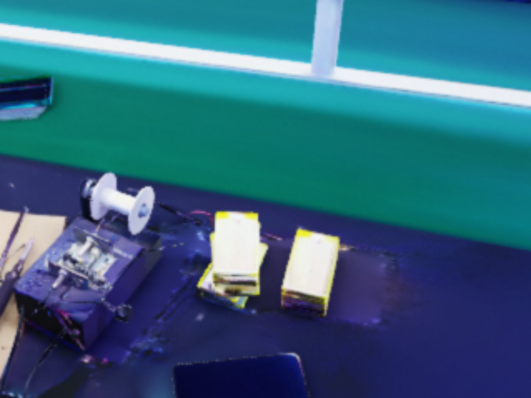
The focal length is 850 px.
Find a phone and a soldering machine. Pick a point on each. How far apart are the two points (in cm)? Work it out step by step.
Phone: at (288, 383), depth: about 106.7 cm
Soldering machine: at (105, 247), depth: about 116.1 cm
Offset in the image plane: about 28.1 cm
Depth offset = 116.1 - 106.7 = 9.4 cm
Straight-line distance = sqrt(offset in the image plane^2 + depth offset^2) = sqrt(28.1^2 + 9.4^2) = 29.6 cm
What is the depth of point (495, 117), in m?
1.47
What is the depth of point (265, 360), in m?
1.09
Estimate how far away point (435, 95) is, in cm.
151.6
